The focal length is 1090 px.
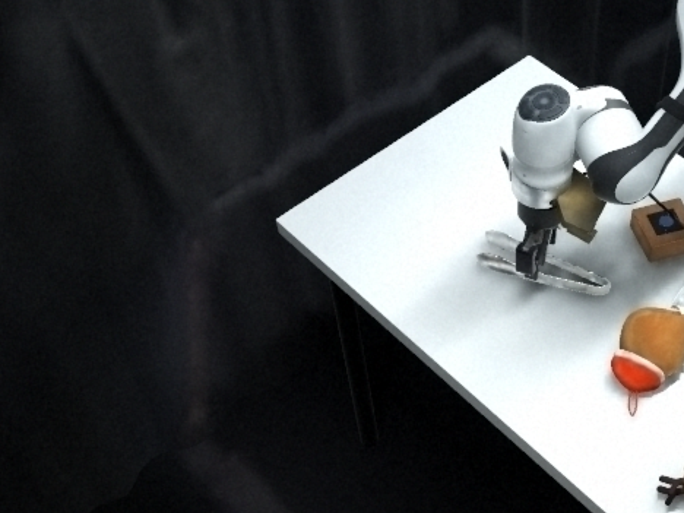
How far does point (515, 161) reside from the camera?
153.9 cm

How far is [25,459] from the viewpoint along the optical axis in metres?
2.18

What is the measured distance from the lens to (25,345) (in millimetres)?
1984

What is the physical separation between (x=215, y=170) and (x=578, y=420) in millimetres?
825

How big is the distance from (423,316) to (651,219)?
1.343 ft

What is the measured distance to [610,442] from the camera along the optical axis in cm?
154.0

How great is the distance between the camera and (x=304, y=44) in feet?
6.49

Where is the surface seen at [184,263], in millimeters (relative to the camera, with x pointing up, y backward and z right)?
(-14, -2163, -297)

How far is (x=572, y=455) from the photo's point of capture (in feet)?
5.04

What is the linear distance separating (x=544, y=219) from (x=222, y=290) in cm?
86.2

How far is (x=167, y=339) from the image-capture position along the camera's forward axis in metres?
2.20

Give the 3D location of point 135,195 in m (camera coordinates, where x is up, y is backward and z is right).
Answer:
(0.106, -1.946, -0.350)

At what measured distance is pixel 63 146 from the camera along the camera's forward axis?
1772 mm

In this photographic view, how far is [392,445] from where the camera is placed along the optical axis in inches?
95.55

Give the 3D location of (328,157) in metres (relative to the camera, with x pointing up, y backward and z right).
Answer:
(0.199, -2.205, -0.025)
